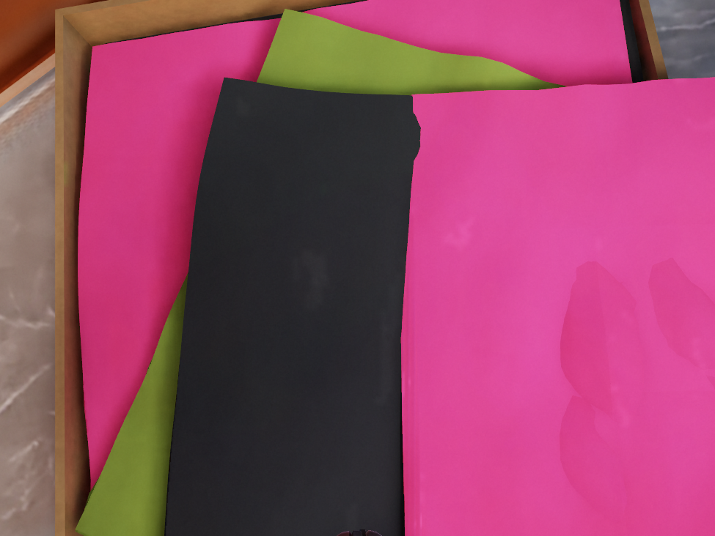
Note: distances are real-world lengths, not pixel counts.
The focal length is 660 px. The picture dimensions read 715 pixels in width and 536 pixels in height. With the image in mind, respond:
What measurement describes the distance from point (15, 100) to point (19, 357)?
0.12m

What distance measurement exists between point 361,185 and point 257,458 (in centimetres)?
8.2

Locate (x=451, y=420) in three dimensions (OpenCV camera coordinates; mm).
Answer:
(25, 40, 173)

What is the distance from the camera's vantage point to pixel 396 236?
18.8cm

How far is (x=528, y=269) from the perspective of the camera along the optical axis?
0.18m

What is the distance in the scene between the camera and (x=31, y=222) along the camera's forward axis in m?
0.28

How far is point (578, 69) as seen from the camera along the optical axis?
0.693ft

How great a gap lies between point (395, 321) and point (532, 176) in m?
0.06

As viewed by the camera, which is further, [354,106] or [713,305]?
[354,106]

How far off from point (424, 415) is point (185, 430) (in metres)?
0.07

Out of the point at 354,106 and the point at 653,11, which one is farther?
the point at 653,11

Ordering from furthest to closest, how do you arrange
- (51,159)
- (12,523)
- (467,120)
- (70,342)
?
(51,159), (12,523), (70,342), (467,120)

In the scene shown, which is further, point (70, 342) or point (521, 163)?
point (70, 342)

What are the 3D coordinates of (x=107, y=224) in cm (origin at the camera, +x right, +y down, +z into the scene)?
(-8.2, -1.4, 21.9)

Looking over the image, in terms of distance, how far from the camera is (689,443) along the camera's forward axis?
16.2 cm

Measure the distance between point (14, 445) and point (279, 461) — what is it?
0.447ft

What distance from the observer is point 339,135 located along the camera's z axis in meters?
0.20

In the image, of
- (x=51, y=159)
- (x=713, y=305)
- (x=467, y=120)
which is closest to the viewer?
(x=713, y=305)

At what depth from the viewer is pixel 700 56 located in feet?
0.86

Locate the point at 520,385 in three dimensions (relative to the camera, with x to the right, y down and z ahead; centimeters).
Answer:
(4.2, 3.1, 17.2)

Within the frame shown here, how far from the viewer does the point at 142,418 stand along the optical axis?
0.648 feet

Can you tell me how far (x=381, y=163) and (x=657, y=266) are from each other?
81 millimetres

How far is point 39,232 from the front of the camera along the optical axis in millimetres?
281
